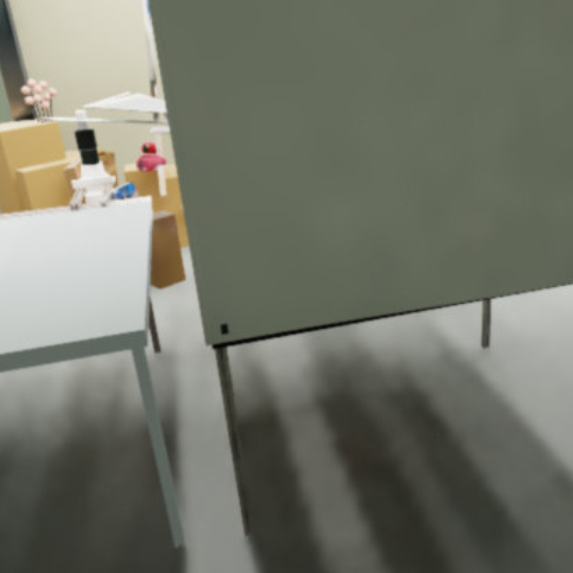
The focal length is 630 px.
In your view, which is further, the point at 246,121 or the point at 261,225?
the point at 261,225

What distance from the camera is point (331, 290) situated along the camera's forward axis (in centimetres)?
173.7

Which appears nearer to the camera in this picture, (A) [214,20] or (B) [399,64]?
(A) [214,20]

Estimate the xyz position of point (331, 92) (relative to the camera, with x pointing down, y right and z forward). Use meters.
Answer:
(-0.471, 0.108, 1.528)

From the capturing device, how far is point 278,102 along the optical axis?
1.516m

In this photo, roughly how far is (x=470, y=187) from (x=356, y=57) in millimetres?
471

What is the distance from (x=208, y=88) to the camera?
4.848ft

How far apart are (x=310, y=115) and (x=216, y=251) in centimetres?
41.4

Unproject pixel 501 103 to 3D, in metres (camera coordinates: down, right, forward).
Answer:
(-0.481, 0.563, 1.612)

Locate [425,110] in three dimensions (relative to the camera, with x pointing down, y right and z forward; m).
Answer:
(-0.449, 0.355, 1.585)

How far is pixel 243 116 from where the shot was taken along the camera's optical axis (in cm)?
151.5

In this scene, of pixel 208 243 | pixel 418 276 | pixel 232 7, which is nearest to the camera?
pixel 232 7

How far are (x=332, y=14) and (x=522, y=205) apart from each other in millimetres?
740

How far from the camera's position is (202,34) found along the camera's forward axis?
4.692ft

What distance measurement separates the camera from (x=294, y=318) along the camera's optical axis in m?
1.752

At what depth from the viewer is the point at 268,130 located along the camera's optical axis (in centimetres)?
153.8

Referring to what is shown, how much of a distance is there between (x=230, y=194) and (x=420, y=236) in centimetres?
52.8

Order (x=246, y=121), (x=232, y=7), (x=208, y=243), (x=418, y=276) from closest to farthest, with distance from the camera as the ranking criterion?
1. (x=232, y=7)
2. (x=246, y=121)
3. (x=208, y=243)
4. (x=418, y=276)

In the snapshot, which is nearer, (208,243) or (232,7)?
(232,7)

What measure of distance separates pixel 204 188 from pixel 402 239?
0.544 metres

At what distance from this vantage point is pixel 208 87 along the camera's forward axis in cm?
147.6

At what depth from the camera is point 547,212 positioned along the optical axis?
175.4cm

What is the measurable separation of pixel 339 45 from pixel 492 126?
0.468 meters
